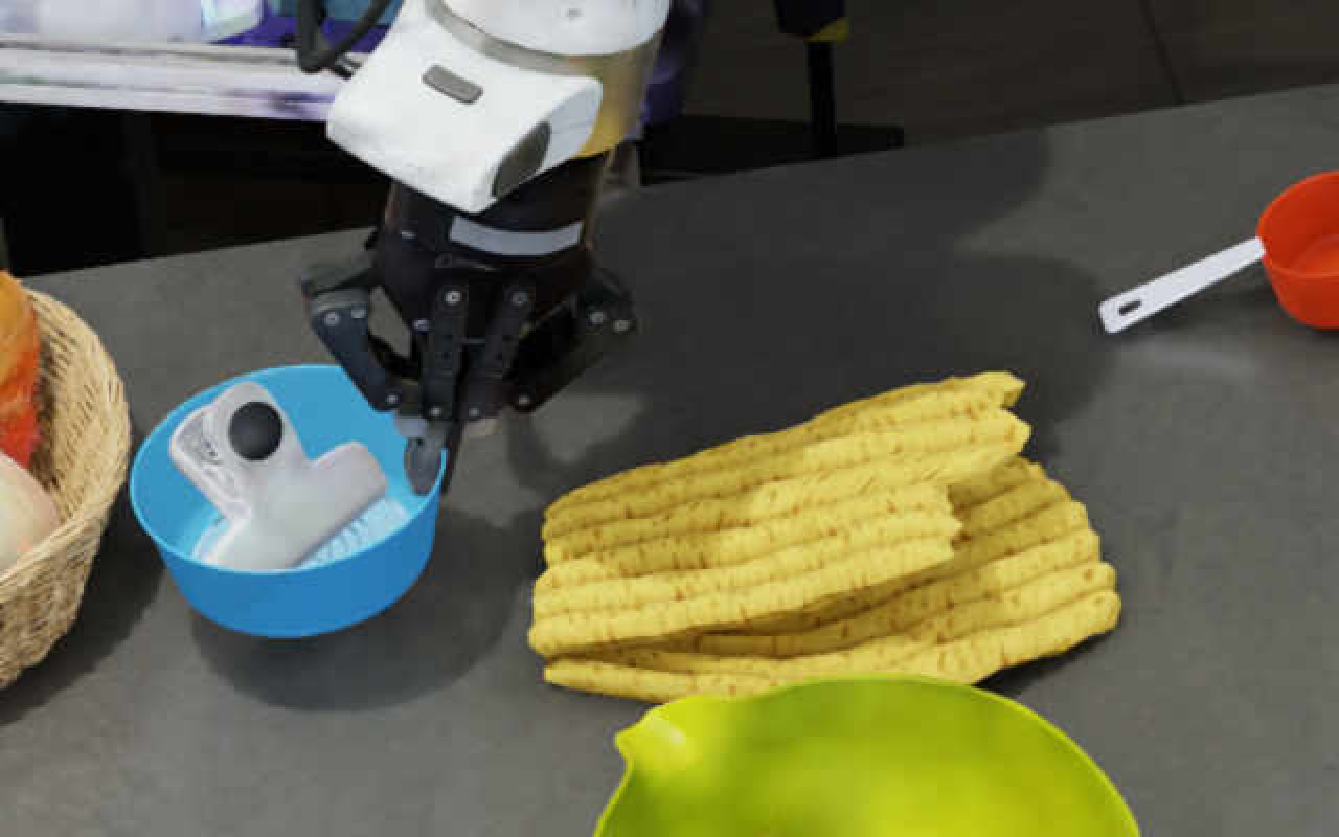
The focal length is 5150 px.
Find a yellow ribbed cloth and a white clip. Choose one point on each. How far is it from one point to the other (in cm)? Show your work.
Yellow ribbed cloth: pixel (869, 574), depth: about 189.3 cm
White clip: pixel (289, 519), depth: about 193.6 cm
Difference in the image plane: about 21.7 cm
Depth difference = 193.6 - 189.3 = 4.3 cm
Distance = sqrt(difference in the image plane^2 + depth difference^2) = sqrt(21.7^2 + 4.3^2) = 22.1 cm
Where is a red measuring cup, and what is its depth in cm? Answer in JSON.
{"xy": [1312, 275], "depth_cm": 204.6}
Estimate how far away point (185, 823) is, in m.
1.909
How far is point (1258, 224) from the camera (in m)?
2.078
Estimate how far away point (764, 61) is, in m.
3.759
